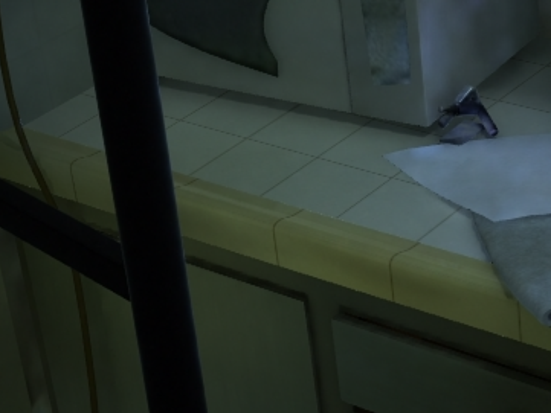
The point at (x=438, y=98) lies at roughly 2.16 m from the camera.
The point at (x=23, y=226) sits 1.16 m from the camera.
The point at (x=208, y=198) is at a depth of 2.08 m.
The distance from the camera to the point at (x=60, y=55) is 2.36 m.
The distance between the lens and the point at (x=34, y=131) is 2.30 m.
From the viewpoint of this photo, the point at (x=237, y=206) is 2.06 m away.
